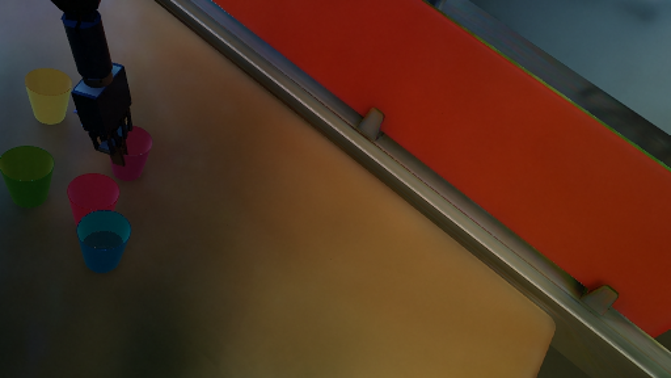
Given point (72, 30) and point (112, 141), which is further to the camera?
point (112, 141)

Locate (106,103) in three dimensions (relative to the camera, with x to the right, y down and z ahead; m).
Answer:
(-0.343, -0.129, 0.796)

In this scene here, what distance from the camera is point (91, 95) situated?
2.523ft

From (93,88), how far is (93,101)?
0.022 meters

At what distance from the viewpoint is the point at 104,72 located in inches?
29.97

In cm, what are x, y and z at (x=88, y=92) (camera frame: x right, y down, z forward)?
(-35.9, -14.0, 77.1)

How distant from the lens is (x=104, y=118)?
0.803 m

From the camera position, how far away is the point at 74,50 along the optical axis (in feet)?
2.377

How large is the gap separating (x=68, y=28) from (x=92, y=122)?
0.161 metres

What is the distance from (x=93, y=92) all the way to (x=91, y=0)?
14.4 cm

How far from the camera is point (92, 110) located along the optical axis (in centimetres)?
78.7

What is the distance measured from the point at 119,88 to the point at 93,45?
0.111m

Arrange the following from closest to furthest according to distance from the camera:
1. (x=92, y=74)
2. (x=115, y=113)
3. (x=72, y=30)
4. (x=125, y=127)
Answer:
(x=72, y=30) → (x=92, y=74) → (x=115, y=113) → (x=125, y=127)

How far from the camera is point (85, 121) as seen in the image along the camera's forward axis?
0.811 meters

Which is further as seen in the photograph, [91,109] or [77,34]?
[91,109]

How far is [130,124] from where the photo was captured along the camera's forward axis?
0.903 m

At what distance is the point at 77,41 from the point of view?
0.707 m
